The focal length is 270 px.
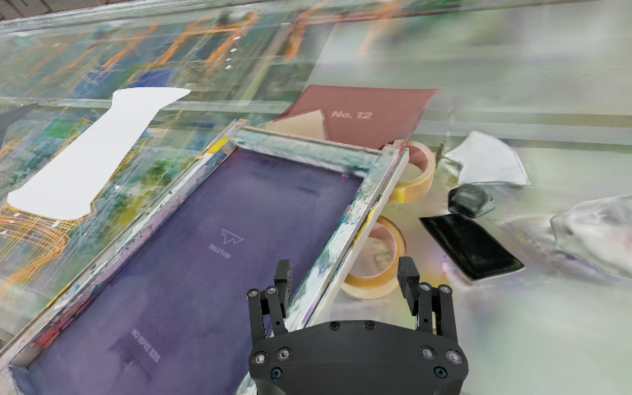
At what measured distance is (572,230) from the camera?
347mm

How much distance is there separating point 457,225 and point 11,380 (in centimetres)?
62.6

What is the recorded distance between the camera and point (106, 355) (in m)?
0.367

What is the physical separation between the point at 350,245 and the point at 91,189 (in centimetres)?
64.4

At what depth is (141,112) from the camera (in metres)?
0.786

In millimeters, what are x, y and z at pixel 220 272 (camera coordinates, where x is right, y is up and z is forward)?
(-138, -109, 395)

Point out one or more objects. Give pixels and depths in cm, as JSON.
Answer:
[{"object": "white flat cutout", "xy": [75, 168], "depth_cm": 69.8}, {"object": "white scrap", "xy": [489, 165], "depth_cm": 44.9}, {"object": "reddish-brown sheet", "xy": [366, 106], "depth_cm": 59.5}]

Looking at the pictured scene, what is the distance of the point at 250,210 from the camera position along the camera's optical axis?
456 mm

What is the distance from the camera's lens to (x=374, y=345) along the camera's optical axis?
0.118 metres

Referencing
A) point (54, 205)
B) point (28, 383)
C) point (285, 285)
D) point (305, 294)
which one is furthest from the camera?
point (54, 205)

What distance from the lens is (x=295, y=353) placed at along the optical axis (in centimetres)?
11.6

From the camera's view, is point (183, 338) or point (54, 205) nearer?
point (183, 338)

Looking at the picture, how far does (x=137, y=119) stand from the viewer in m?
0.768

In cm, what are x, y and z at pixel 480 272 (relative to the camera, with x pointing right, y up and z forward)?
(20.1, -9.2, 33.2)

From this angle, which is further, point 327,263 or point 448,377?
point 327,263

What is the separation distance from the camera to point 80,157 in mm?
721

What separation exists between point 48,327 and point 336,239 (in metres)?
0.446

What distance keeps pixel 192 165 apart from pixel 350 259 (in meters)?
0.394
